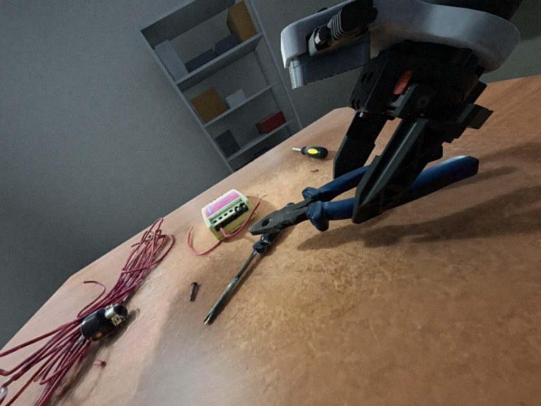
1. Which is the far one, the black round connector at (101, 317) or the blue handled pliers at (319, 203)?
The black round connector
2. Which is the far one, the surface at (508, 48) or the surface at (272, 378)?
The surface at (272, 378)
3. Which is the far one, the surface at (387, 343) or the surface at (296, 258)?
The surface at (296, 258)
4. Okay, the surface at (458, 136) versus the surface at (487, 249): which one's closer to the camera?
The surface at (458, 136)
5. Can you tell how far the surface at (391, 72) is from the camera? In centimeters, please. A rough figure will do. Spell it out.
Ten centimetres
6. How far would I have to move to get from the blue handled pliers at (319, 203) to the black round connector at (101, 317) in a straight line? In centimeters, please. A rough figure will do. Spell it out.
Thirty centimetres
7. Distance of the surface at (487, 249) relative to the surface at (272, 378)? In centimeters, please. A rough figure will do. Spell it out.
Sixteen centimetres
